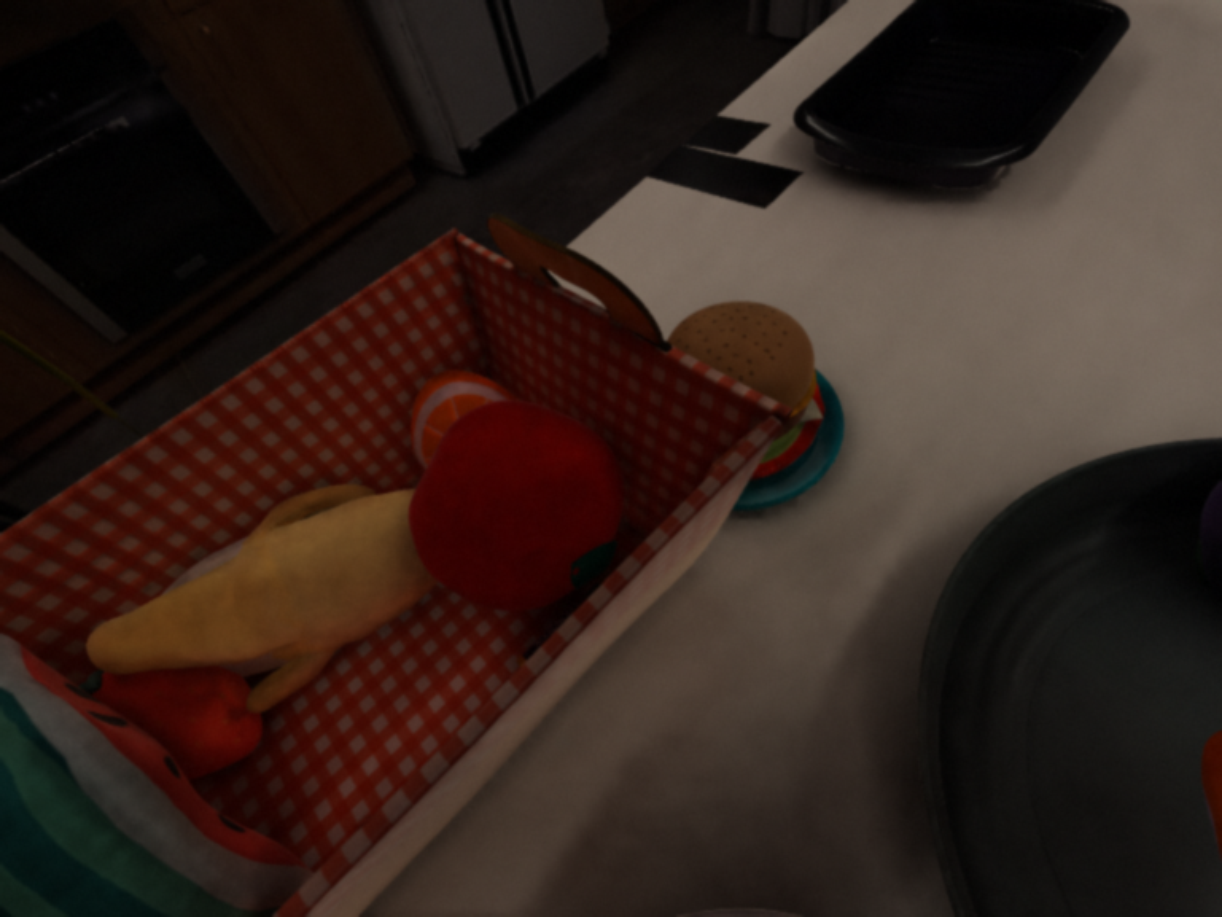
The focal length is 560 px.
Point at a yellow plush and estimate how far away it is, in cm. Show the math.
Position in the image: (325, 596)
Edges: (232, 544), (319, 673)
Apparent span = √((319 - 232)² + (673 - 544)²) = 156 px
Real span ≈ 6.1 cm
Depth = focal length · real span / apparent span = 560 · 6.1 / 156 = 21.9 cm
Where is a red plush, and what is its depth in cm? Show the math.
Position in the image: (484, 507)
Edges: (474, 603), (568, 415)
Apparent span = √((568 - 474)² + (603 - 415)²) = 210 px
Real span ≈ 7.7 cm
Depth = focal length · real span / apparent span = 560 · 7.7 / 210 = 20.5 cm
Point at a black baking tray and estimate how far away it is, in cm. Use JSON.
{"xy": [907, 107], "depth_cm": 42.7}
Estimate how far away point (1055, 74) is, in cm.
41.8
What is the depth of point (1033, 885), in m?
0.166
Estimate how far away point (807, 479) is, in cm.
25.4
